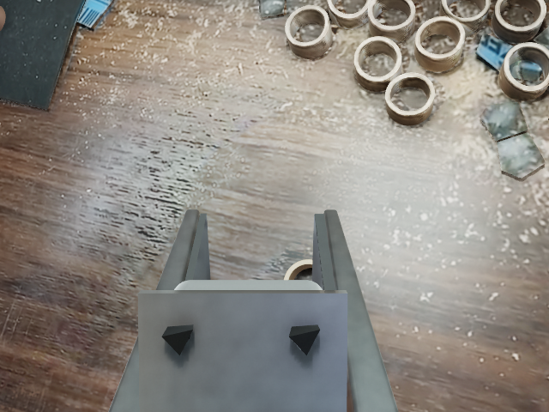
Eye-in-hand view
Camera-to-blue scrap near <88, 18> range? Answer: 30.6 cm
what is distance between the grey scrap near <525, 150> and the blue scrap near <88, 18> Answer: 21.9 cm
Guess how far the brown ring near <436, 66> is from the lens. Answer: 26.0 cm
